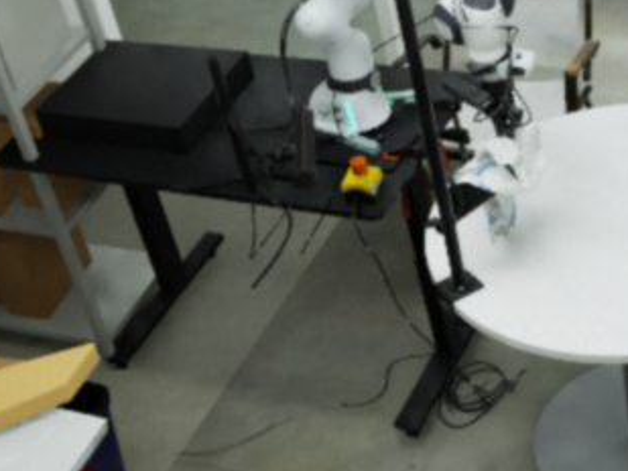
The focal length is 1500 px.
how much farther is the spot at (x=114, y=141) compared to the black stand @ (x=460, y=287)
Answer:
2.1 ft
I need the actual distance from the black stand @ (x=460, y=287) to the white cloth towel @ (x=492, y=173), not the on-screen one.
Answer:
0.9 ft
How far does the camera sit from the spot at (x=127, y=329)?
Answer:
15.0 ft
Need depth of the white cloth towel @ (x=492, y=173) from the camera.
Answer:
10.4 ft
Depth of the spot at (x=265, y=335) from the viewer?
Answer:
14.5 ft
